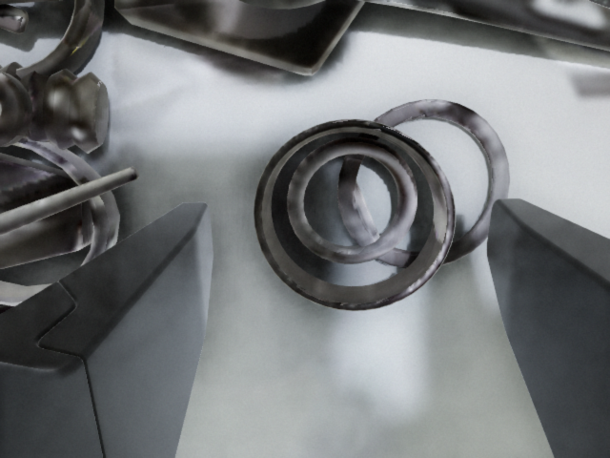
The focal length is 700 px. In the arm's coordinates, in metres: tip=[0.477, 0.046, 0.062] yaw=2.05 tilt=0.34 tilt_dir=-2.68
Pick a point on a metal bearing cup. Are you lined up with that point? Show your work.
Metal bearing cup: pixel (370, 242)
Spot straight below the gripper: (343, 217)
Error right in the picture ≈ 0.005 m
Error up in the picture ≈ -0.005 m
Picture right, in the arm's axes = (cos(yaw), sin(yaw)) = (cos(2.05), sin(2.05)) = (-0.461, 0.887)
Picture up, in the arm's axes = (-sin(yaw), cos(yaw)) = (-0.887, -0.461)
Move = error right · picture right + error up · picture up = 0.005 · (-0.461, 0.887) + (-0.005) · (-0.887, -0.461) = (0.002, 0.007) m
New position = tip + move = (0.477, 0.046) + (0.002, 0.007) = (0.479, 0.053) m
Length of the move = √(0.002² + 0.007²) = 0.007 m
Lined up (within 0.02 m)? 0.007 < 0.02, so yes
